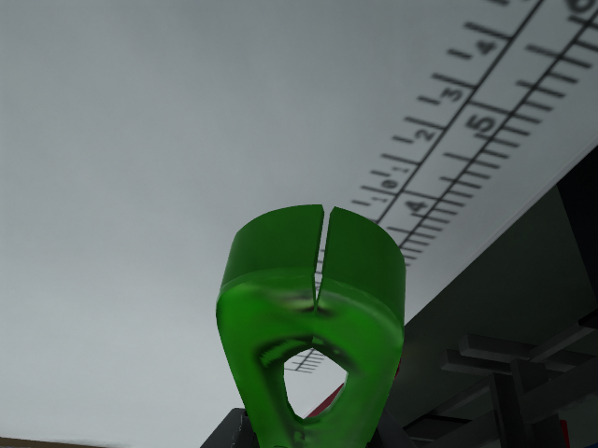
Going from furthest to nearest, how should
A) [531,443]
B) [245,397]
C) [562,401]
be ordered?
[531,443], [562,401], [245,397]

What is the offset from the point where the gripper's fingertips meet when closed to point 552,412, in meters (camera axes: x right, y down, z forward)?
(0.766, 0.532, 1.548)

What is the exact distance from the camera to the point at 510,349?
1866 mm

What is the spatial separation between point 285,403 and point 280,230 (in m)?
0.03

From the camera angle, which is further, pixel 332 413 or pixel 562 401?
pixel 562 401

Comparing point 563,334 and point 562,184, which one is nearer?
point 562,184

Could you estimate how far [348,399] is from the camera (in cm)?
6.4

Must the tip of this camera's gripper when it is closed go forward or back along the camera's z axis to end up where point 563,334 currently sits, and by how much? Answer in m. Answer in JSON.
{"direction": "forward", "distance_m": 1.647}

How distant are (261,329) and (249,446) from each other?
0.120 feet

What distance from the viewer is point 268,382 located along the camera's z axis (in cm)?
6.3

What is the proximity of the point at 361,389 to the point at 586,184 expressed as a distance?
395mm

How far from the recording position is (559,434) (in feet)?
5.72

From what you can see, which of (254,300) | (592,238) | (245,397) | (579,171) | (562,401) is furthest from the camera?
(562,401)

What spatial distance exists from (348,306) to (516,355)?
201.1 centimetres

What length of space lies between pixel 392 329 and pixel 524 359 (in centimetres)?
204.0

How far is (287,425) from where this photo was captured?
0.08 meters

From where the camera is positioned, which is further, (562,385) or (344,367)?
(562,385)

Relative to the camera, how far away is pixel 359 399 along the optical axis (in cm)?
6.4

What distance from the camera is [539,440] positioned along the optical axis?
1.71 meters

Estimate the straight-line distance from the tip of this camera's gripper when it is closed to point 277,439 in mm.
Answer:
12

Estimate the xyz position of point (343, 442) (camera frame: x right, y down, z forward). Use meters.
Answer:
(0.007, 0.033, 0.082)

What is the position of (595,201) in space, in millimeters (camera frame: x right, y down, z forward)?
(210, -16, 384)

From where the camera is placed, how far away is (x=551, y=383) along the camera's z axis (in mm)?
1663

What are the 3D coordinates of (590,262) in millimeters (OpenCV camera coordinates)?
(202, 27, 377)

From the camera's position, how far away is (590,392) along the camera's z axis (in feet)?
4.98

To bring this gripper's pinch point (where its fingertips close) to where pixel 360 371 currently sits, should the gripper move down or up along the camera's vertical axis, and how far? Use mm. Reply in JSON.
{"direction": "up", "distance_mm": 23}
